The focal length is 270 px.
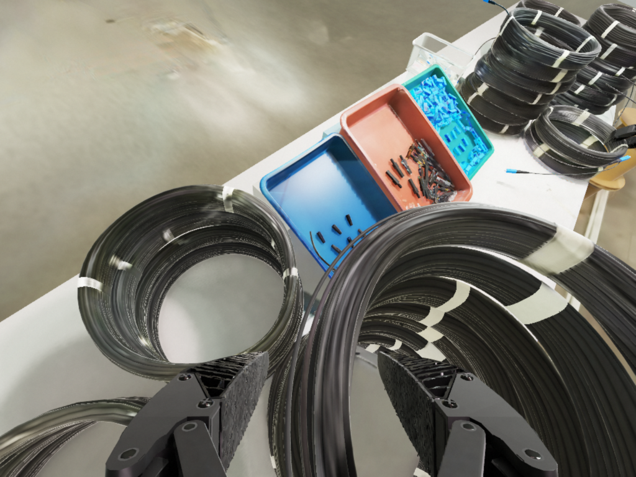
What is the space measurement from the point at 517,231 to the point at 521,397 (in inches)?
7.05

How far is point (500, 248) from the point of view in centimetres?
22.1

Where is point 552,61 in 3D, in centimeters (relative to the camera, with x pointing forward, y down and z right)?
(72.0, -47.4, 62.9)

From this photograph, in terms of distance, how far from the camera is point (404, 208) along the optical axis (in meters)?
0.58

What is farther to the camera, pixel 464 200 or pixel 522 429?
pixel 464 200

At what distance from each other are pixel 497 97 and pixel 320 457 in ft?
3.52

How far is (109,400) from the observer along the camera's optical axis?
314 millimetres

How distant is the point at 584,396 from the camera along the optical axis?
0.21m

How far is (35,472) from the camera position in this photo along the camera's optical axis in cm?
34.0

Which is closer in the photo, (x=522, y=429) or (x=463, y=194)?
(x=522, y=429)

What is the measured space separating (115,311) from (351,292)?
1.148 feet

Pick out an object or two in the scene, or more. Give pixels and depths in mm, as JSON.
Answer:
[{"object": "black cable coil", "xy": [324, 446], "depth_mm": 111}]

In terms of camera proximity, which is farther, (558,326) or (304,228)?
(304,228)

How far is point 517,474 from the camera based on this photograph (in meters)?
0.07

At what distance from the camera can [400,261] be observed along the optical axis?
8.50 inches

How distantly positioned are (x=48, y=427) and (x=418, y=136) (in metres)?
0.85

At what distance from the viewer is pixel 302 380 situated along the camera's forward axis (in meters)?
0.13

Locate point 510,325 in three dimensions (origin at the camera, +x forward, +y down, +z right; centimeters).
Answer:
(25.8, 8.3, 18.5)
